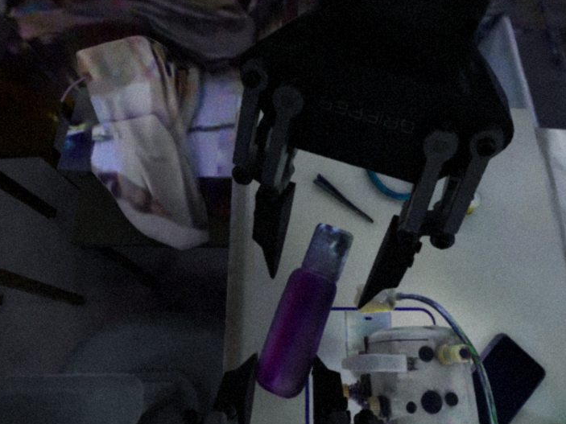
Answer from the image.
Q1. Is it more than 40 cm from the camera to the pale yellow cylindrical peg at <455, 354>?
a. Yes
b. No
A1. b

Q2. Please tell me the depth of the spot at pixel <138, 18> as seen from the camera.
a. 177.2 cm
b. 99.9 cm
A2. b

Q3. depth of the small purple stick at <282, 364>
a. 19.6 cm
b. 13.1 cm
c. 8.8 cm
d. 29.4 cm
A3. a

Q4. What depth does the camera see the spot at pixel <142, 125> at?
a. 54.1 cm
b. 89.3 cm
c. 19.8 cm
d. 32.7 cm
A4. b

Q5. Give the depth of the spot at pixel <149, 377> relative to the camera.
a. 169.0 cm
b. 89.4 cm
A5. b

Q6. Calculate the distance from the spot at pixel <142, 125> to the small purple stick at <282, 364>.
a. 128.0 cm
b. 80.8 cm
A6. b

